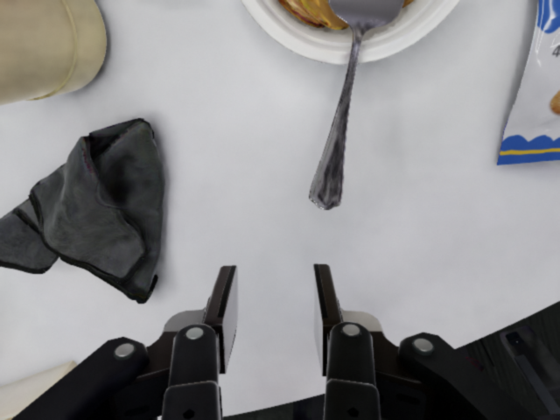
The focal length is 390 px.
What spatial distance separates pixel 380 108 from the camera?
0.317 metres

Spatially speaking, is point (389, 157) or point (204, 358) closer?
point (204, 358)

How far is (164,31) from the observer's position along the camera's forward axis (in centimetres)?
30.6

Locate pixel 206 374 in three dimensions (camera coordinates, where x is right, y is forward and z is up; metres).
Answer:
(-0.018, 0.097, -0.041)

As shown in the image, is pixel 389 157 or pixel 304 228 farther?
pixel 304 228

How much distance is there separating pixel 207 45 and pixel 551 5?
24.3 centimetres

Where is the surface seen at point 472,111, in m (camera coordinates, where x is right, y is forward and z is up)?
(0.154, 0.313, 0.079)

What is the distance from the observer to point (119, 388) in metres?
0.098

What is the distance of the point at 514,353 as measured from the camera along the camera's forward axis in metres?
0.491

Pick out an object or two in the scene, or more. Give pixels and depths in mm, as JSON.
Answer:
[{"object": "brown snack", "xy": [311, 22], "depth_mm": 263}, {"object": "black cloth", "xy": [102, 199], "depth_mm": 306}, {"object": "metal serving utensil", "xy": [328, 174], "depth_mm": 240}]

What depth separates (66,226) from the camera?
0.317m

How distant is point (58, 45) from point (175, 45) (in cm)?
8.8

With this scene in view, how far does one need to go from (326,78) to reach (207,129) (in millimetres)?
108

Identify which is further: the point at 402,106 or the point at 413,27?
the point at 402,106

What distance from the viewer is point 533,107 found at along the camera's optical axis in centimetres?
28.8

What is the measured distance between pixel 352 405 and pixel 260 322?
0.345 meters

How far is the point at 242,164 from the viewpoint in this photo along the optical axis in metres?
0.346

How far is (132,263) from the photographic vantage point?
13.88 inches
